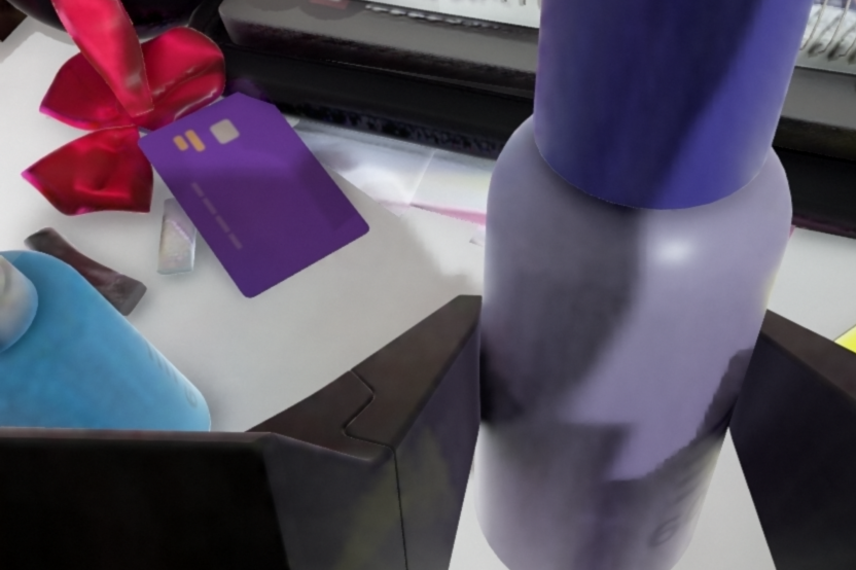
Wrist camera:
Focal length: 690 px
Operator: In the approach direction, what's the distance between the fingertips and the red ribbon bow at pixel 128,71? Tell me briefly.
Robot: The red ribbon bow at pixel 128,71 is 0.197 m ahead.
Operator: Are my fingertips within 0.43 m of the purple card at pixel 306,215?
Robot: yes
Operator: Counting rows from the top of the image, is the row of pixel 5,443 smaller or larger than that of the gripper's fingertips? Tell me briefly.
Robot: The row number is larger for pixel 5,443.
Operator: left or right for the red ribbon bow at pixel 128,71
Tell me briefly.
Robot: Left, judging by the image.
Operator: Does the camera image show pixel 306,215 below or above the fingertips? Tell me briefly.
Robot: Pixel 306,215 appears above the fingertips in the camera image.
